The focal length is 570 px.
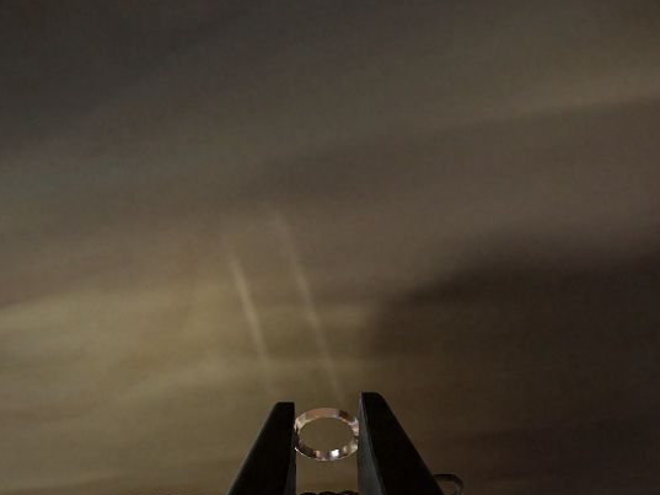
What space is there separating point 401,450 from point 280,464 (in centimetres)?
1.5

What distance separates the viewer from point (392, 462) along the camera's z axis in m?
0.068

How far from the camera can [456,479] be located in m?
0.150

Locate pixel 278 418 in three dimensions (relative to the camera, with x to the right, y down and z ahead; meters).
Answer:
(-0.008, 0.026, 0.084)

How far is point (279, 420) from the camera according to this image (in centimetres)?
8.3

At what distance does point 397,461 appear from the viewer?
69 mm

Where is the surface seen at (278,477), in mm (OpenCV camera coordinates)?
(-6, 28, 69)

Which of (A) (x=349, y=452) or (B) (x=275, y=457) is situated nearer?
(B) (x=275, y=457)

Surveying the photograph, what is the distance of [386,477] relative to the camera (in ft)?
0.214

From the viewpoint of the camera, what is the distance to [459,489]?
152 mm

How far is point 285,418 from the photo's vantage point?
0.084m

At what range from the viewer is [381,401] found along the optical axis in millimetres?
85

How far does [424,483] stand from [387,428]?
1.3 centimetres

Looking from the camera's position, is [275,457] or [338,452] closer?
[275,457]

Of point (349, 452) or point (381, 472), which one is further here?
point (349, 452)

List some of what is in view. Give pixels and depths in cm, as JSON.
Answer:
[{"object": "silver ring", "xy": [322, 410], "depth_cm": 8.9}]
